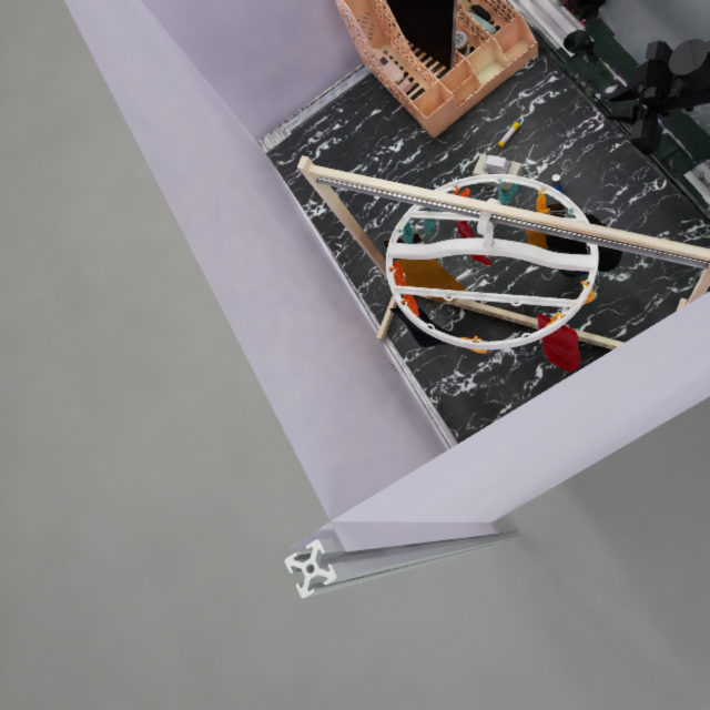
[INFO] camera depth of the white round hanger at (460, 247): 1.02 meters
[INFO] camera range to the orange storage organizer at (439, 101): 1.62 meters
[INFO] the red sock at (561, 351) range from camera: 1.19 meters
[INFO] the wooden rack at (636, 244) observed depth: 0.83 meters
